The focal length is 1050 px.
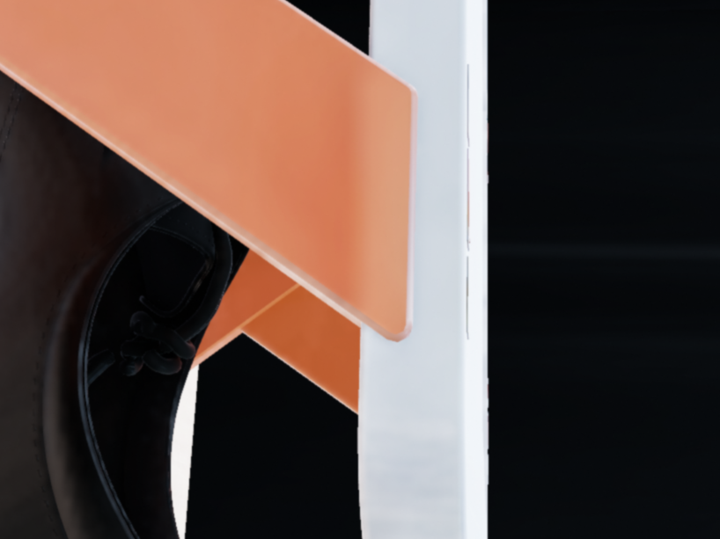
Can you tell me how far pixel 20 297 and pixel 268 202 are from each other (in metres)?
0.096

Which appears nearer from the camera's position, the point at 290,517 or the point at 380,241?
the point at 380,241

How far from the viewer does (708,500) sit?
62.95 inches

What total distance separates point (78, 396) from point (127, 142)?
3.29 inches

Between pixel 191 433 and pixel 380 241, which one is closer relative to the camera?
pixel 380 241

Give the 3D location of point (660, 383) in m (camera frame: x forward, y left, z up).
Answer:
(1.604, -0.466, -0.177)

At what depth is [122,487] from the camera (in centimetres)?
27.3

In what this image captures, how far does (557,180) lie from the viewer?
1685mm

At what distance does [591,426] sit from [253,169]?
1563mm

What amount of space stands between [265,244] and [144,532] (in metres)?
0.149

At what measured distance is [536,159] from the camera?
169.0 centimetres

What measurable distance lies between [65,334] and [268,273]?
174 millimetres

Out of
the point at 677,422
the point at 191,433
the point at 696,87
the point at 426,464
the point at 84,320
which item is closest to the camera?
the point at 426,464

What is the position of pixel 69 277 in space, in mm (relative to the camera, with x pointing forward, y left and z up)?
(213, 58, -2)

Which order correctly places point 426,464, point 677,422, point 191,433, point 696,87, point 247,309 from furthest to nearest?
point 696,87, point 677,422, point 191,433, point 247,309, point 426,464

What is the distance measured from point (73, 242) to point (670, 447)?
1531 mm

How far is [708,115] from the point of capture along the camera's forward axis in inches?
67.45

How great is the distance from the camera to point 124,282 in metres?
0.299

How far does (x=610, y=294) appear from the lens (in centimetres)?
165.7

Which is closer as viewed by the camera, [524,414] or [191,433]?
[191,433]

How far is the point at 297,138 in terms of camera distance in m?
0.136

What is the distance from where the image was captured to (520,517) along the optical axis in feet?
5.330

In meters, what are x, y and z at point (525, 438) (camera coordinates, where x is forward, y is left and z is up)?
(1.645, -0.263, -0.268)
